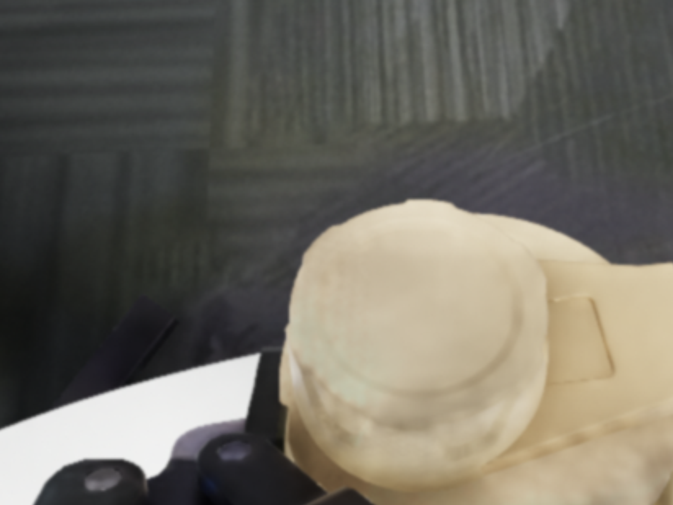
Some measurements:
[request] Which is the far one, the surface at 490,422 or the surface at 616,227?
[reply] the surface at 616,227
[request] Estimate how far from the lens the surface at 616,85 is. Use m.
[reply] 1.33 meters
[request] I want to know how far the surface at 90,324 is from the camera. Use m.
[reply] 1.24 meters
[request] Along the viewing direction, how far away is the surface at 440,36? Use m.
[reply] 1.37 meters
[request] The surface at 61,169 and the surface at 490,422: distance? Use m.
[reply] 1.33 meters
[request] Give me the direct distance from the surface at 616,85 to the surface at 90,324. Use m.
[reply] 0.98 meters
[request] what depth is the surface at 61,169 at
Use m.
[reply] 1.33 meters
